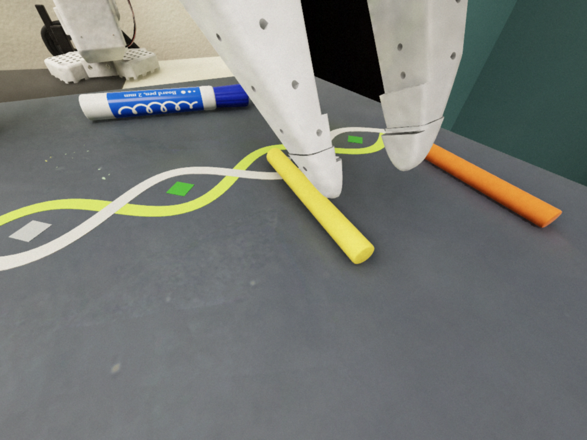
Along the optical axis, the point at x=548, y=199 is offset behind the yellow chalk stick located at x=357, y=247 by 42 mm.
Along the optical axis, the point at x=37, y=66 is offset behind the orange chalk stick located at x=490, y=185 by 203 mm.
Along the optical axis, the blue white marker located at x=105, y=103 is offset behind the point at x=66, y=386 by 105 mm.
